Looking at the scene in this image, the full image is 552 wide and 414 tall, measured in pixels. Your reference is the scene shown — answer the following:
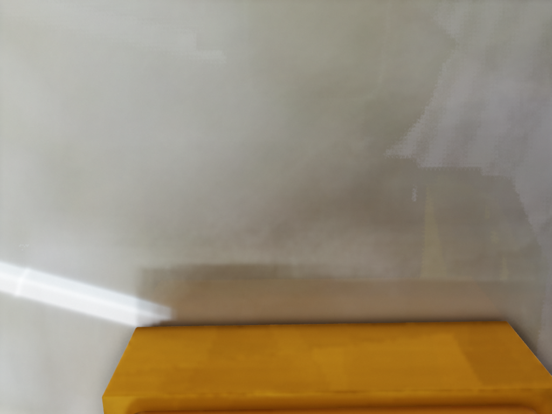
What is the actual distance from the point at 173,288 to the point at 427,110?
5.0 cm

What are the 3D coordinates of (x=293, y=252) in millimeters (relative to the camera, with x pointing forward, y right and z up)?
(91, 3, -7)

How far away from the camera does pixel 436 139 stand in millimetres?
86

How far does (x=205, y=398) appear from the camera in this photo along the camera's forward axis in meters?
0.077

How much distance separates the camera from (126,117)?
0.280 feet

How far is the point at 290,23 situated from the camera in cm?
8.1

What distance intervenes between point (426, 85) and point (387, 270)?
0.030m

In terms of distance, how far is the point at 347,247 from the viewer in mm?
91

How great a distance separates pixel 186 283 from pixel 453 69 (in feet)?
0.178

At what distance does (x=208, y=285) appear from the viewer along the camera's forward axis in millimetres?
93

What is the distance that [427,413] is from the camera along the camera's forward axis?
7.6 cm

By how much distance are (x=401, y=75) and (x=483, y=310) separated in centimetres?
4.2

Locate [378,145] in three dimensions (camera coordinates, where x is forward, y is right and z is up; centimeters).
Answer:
(8.6, 1.6, 1.0)

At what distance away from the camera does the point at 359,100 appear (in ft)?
0.277

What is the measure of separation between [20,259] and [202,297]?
0.031 m

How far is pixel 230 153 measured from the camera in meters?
0.087

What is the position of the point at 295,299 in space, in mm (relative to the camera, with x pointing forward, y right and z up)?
(94, 3, -16)
